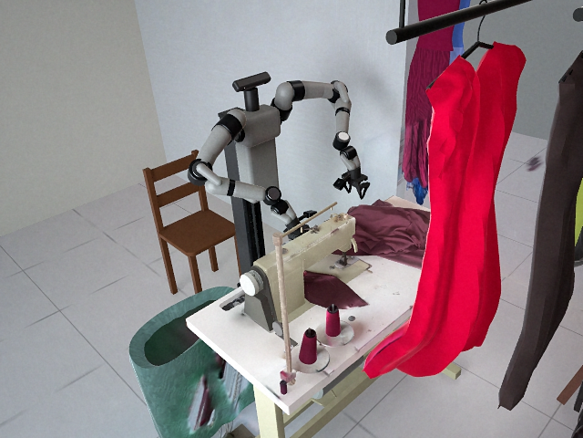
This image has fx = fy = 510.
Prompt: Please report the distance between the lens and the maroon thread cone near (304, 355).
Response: 1.51m.

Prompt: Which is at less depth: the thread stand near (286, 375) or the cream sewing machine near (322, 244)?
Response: The thread stand.

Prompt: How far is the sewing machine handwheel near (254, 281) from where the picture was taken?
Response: 1.64m.

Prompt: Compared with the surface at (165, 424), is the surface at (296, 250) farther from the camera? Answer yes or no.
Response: No.

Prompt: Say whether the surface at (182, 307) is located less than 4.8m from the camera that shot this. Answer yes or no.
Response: Yes.

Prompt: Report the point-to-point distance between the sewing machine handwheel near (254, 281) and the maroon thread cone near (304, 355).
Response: 0.29m.

